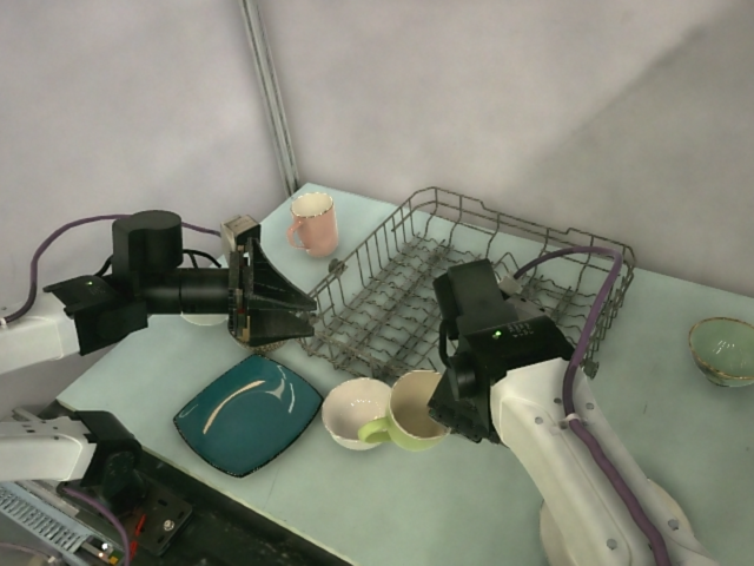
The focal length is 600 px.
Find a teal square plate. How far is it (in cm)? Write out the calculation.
Pixel: (265, 388)
Edges: (203, 459), (292, 371)
Span in pixels = sqrt((292 - 203)^2 + (459 - 371)^2) = 125 px
True span ≈ 18.6 cm
Distance = focal length * true span / span in pixels = 600 * 18.6 / 125 = 89.3 cm
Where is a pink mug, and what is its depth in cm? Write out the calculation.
Pixel: (316, 222)
Edges: (312, 192), (312, 255)
Span in pixels = 255 - 192 = 63 px
True span ≈ 12.6 cm
Distance = focal length * true span / span in pixels = 600 * 12.6 / 63 = 120.0 cm
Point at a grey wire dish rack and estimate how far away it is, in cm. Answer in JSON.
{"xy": [339, 269], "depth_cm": 104.5}
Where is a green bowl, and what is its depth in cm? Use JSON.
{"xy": [732, 344], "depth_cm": 93.2}
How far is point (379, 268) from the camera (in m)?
1.170
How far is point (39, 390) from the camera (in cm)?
99.9
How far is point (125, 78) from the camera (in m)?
0.980
